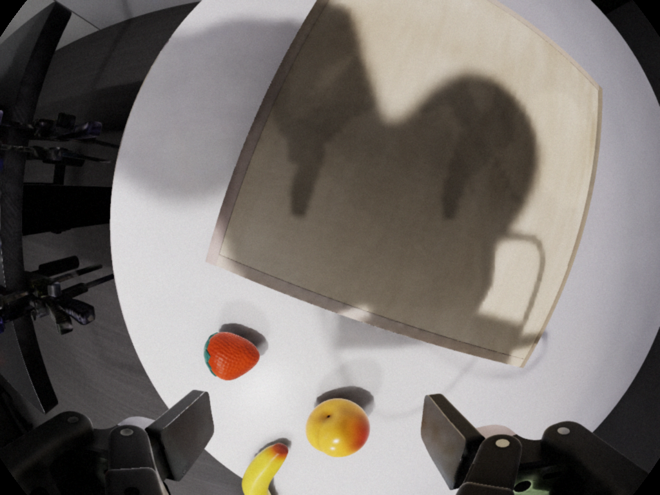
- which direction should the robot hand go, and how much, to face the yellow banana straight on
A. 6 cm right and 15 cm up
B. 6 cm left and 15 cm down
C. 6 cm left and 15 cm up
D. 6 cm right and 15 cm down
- B
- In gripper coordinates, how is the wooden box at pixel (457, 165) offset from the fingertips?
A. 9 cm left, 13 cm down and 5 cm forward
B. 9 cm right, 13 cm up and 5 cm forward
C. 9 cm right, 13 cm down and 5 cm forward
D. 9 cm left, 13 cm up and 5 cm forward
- B
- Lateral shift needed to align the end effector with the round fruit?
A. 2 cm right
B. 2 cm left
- A
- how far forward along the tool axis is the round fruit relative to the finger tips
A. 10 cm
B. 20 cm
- A
